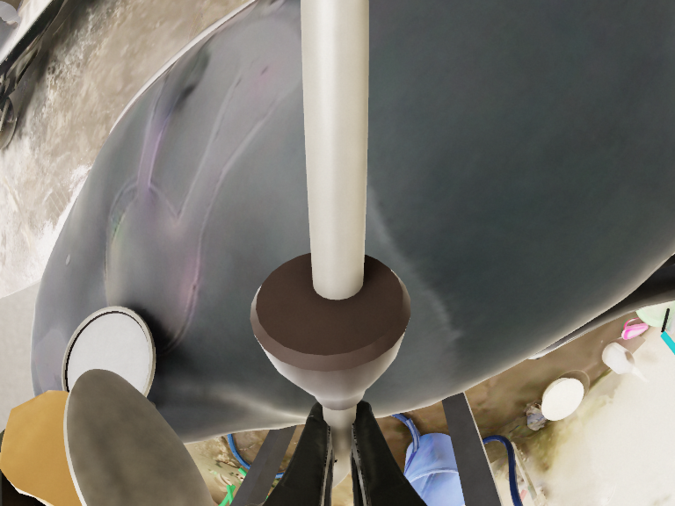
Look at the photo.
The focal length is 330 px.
The round white container at x=561, y=399 — depth?
36.3 inches
Could you estimate how far the white squeeze bottle at x=626, y=365 is from the camera?
30.9 inches
The white squeeze bottle at x=626, y=365 to the turquoise cylinder at x=668, y=328, how far?
8.2 inches
